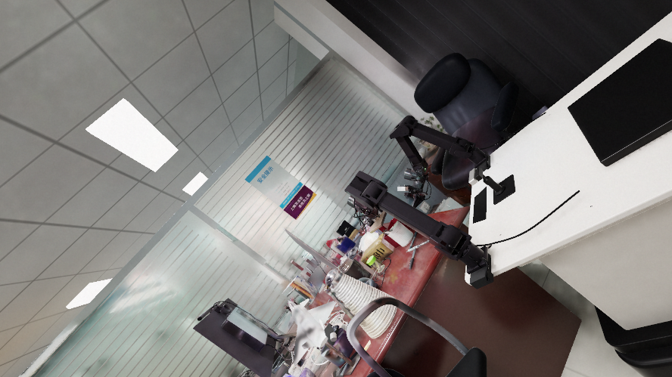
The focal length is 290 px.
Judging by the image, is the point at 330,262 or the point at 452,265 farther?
the point at 330,262

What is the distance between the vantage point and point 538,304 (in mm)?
1122

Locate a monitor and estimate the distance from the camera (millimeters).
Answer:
[241, 329], 1448 millimeters

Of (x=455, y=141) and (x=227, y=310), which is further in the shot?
(x=227, y=310)

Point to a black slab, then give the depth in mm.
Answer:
(645,88), 664 mm

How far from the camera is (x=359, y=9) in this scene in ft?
8.050

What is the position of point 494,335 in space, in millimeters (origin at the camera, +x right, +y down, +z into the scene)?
(597, 551, 1064)

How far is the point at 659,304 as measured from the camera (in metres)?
0.753

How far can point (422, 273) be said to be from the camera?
3.435ft

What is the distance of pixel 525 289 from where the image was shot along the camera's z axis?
1123 mm

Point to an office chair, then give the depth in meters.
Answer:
(470, 372), 0.880 meters

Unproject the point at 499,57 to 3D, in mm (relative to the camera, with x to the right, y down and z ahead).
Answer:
(1171, -938, 1991)

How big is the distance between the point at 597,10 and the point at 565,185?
1.469 metres

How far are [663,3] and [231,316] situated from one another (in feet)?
8.624

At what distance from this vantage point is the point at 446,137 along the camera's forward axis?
49.46 inches

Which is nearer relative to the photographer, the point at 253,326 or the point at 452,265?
the point at 452,265

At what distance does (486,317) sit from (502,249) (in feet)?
1.465

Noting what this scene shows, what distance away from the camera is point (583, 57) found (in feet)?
5.461

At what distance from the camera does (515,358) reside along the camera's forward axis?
1.063m

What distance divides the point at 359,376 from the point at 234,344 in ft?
2.270
